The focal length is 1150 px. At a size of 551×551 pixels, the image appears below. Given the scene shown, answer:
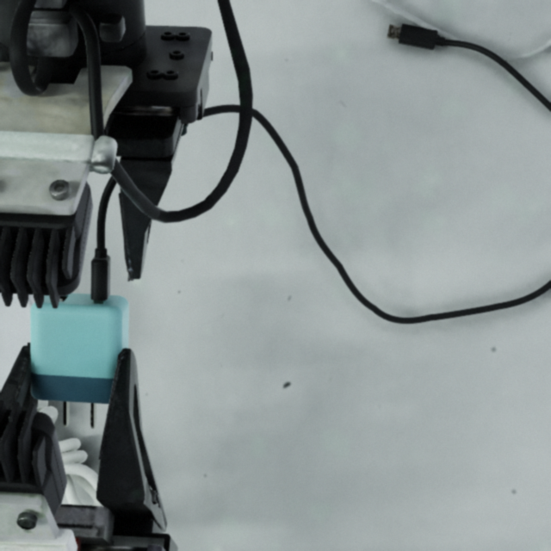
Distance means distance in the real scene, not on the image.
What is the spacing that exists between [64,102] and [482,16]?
0.338 metres

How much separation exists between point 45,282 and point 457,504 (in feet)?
1.069

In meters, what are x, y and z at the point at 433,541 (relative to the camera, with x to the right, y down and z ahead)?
(0.087, 0.146, 0.631)

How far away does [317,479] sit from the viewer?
0.639m

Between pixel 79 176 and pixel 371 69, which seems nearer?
pixel 79 176

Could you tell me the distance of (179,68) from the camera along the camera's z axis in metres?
0.441

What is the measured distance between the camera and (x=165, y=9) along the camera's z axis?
2.227 ft

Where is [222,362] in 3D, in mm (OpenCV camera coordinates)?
(-30, 49, 651)

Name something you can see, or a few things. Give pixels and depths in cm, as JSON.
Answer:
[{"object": "long white cable", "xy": [383, 3], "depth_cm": 65.0}, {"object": "black cable", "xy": [461, 313], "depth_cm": 63.4}]

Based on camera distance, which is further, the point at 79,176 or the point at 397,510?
the point at 397,510

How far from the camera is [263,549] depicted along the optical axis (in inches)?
25.06

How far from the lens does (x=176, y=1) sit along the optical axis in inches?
26.73

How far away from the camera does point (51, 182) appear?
0.385 metres

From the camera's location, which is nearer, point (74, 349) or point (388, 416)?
point (74, 349)

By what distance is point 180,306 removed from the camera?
2.154 ft

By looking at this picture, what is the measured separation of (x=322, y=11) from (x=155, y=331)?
0.210 meters

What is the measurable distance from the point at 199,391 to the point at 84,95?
27.7 centimetres

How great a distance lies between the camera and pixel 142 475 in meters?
0.472
